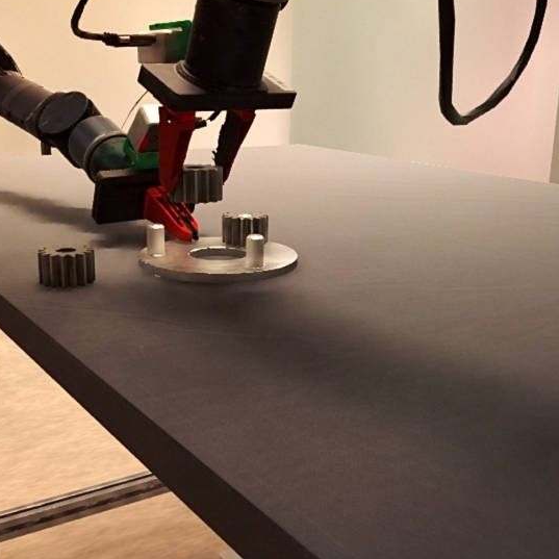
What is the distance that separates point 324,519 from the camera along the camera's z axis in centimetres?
30.5

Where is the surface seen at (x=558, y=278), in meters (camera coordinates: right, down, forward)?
(0.233, -0.001, 0.668)

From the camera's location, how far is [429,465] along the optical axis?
34.8 cm

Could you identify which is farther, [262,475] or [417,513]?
[262,475]

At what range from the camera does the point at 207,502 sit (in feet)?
1.142

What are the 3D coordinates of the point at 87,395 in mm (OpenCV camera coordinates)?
(-110, 66, 458)

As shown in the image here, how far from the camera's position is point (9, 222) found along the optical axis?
0.850 m

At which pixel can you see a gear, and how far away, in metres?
(196, 177), 0.599 metres

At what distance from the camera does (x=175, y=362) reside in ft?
1.515

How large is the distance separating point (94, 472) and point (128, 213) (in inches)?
59.95

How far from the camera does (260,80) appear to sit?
0.572 metres

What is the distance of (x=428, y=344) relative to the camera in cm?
50.2

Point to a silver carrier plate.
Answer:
[265,263]

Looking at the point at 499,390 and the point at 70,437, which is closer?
the point at 499,390

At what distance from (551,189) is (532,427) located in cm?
84.4

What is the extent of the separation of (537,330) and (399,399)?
0.162 meters

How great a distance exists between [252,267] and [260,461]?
0.311 metres

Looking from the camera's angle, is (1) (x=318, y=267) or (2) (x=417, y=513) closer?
(2) (x=417, y=513)

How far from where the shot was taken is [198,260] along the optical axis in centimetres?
66.8
